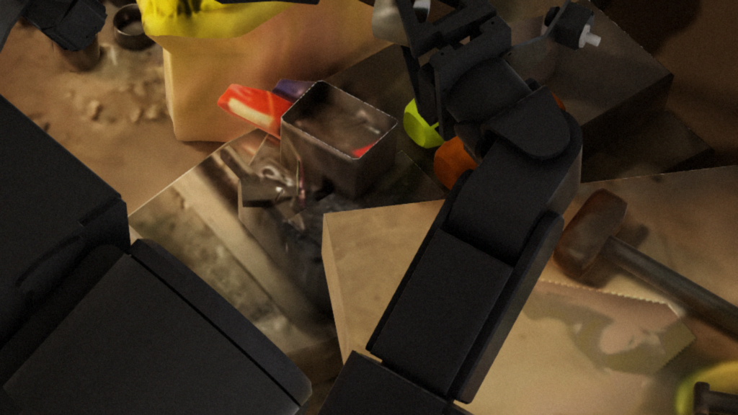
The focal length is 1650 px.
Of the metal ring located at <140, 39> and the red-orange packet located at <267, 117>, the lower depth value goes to the red-orange packet.
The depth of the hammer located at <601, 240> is 1.60 m.
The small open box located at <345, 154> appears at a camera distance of 1.90 m.
